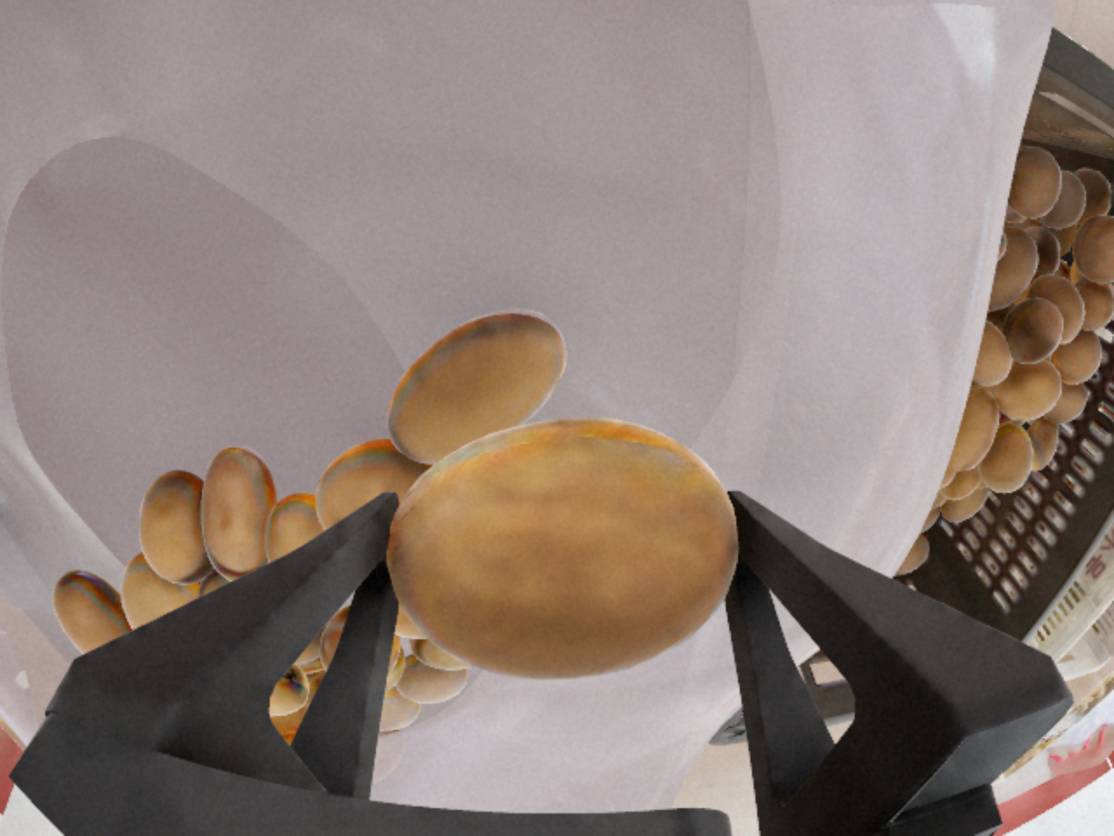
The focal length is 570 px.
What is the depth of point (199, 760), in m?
0.043
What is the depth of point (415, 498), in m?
0.098
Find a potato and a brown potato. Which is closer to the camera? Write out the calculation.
Potato: pixel (516, 354), depth ~ 19.0 cm
Brown potato: pixel (549, 523), depth ~ 8.6 cm
Compare the depths: 8.6 < 19.0
Closer: brown potato
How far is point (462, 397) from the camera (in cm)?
19.2
